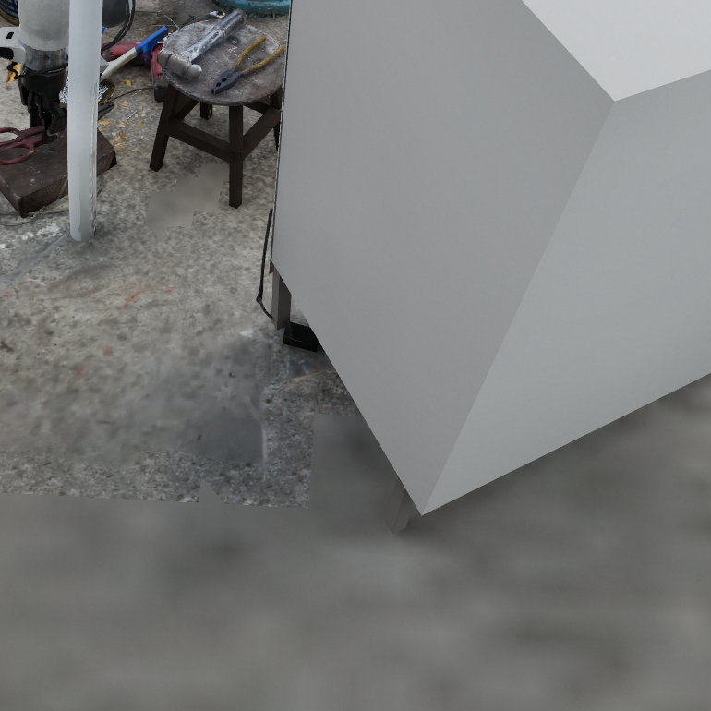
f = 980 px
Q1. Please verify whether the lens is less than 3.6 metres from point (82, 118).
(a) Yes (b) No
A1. (a)

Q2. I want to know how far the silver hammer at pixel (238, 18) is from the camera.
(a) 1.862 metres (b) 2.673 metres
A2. (a)

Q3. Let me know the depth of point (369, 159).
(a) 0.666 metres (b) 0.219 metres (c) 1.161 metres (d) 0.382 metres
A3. (c)

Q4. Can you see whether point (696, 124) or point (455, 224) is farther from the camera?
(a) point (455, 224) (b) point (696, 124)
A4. (a)

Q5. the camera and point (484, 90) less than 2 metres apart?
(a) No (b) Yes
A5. (b)

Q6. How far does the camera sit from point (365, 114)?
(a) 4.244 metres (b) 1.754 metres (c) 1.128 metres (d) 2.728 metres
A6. (c)

